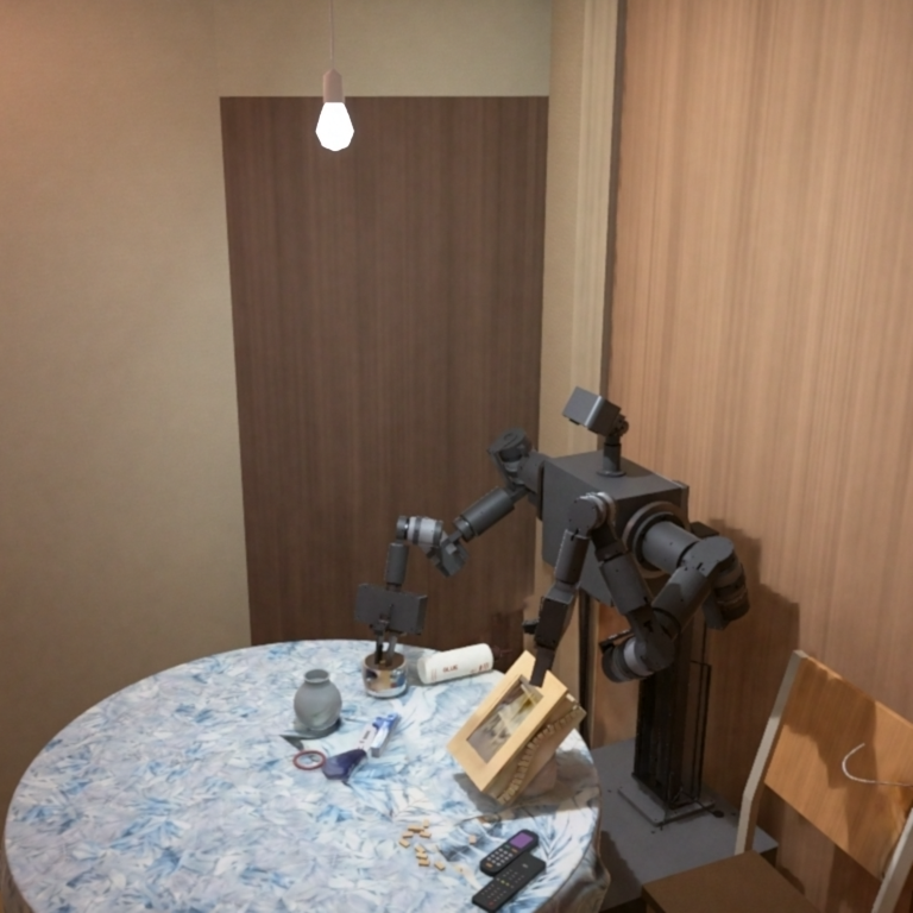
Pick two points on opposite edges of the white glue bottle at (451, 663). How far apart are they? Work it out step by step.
True size ≈ 17.6 cm
Edge pixels: (418, 671), (491, 655)
Apparent size = √((491 - 418)² + (671 - 655)²) = 75 px
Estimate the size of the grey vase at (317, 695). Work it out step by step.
True size ≈ 12.9 cm
Edge pixels: (317, 668), (317, 729)
Apparent size = 729 - 668 = 61 px
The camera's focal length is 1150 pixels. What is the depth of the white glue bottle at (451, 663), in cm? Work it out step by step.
Distance = focal length × true size / apparent size = 1150 × 17.6 / 75 = 269.9 cm
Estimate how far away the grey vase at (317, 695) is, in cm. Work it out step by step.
Distance = focal length × true size / apparent size = 1150 × 12.9 / 61 = 243.2 cm
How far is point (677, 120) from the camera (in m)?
2.80
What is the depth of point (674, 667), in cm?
271.0
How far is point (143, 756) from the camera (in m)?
2.37
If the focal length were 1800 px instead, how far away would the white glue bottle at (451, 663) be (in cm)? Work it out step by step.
Distance = focal length × true size / apparent size = 1800 × 17.6 / 75 = 422.4 cm
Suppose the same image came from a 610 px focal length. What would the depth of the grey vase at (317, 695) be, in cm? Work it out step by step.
Distance = focal length × true size / apparent size = 610 × 12.9 / 61 = 129.0 cm
